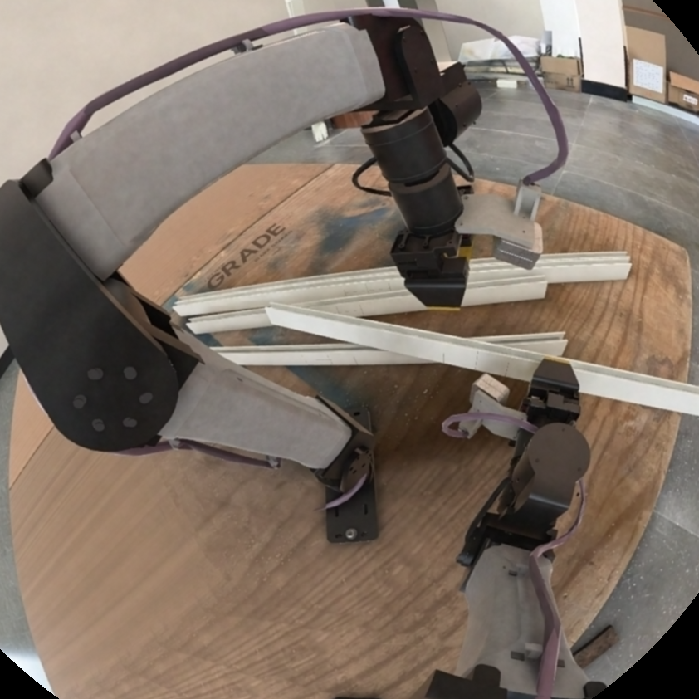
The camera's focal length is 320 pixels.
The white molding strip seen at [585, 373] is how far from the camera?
0.330 metres.
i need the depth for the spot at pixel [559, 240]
0.557 metres.
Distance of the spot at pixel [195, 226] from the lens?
1.174 metres.
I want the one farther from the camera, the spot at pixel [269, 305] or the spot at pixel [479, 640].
The spot at pixel [269, 305].
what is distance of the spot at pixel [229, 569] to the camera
0.383 metres.
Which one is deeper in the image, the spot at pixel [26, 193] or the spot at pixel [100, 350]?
The spot at pixel [100, 350].
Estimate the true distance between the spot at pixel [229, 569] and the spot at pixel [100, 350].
0.454 metres.
